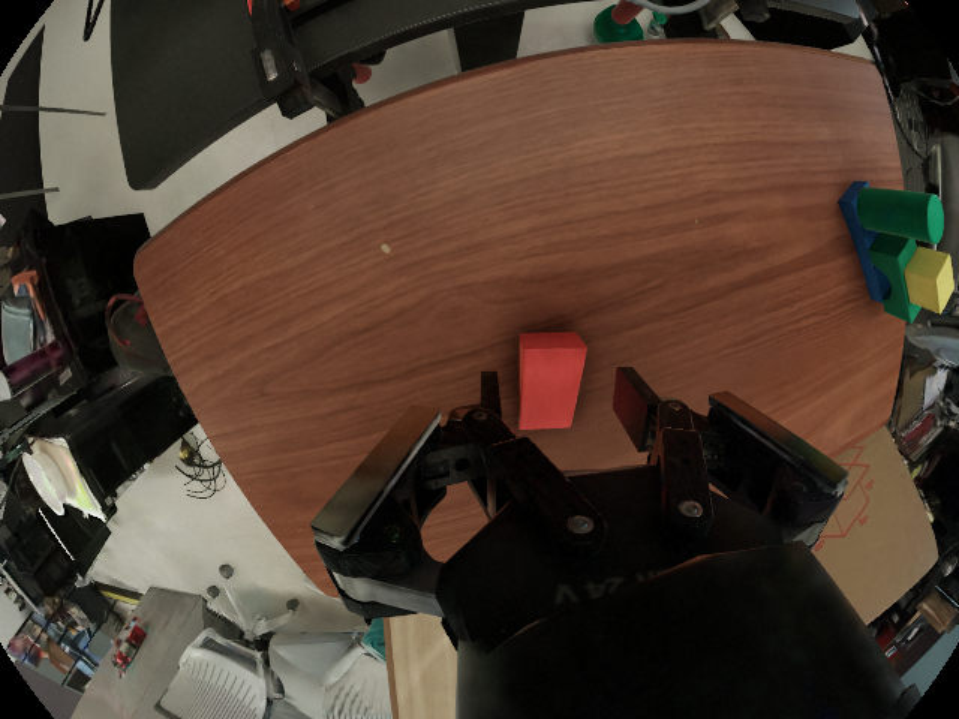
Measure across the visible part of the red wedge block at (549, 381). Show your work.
Actual span ≈ 3.2 cm
Edge pixels: (520, 381), (581, 381)
Span in the image = 581 − 520 = 61 px
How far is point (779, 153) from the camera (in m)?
0.158
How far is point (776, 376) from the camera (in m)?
0.210
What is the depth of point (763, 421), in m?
0.098
